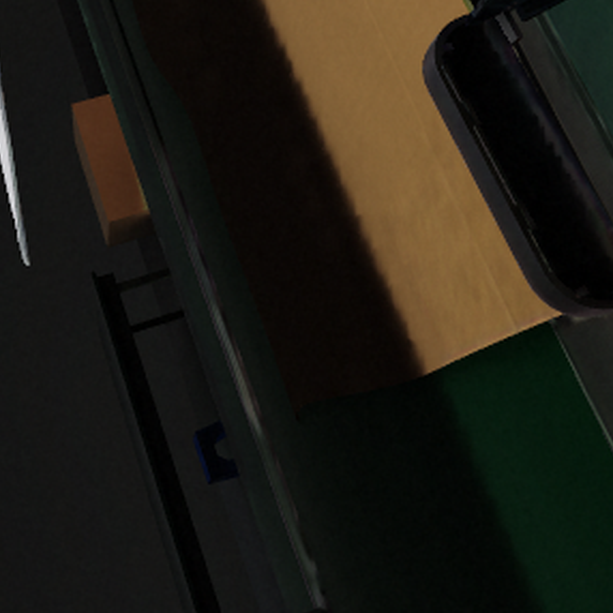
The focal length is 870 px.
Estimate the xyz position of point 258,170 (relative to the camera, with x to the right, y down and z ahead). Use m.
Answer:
(-0.038, -0.107, 0.679)

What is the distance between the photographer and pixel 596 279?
8.18 inches

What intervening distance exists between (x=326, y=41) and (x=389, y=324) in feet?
0.546

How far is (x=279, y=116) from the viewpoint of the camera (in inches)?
22.79

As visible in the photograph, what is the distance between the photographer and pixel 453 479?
52.5 cm

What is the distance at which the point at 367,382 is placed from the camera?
595 mm

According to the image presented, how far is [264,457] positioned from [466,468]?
0.673m

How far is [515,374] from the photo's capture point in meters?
0.411

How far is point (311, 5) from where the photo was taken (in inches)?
17.54

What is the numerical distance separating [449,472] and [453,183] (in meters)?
0.219

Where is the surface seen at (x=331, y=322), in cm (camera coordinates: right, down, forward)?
(1.6, 1.0, 62.9)

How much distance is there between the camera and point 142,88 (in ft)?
3.878

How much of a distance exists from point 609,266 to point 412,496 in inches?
16.43

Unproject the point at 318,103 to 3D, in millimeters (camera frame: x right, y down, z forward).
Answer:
(7, -116, 495)

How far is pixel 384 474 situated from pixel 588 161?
0.400 metres

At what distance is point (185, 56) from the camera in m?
0.792

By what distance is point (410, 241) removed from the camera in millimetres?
436
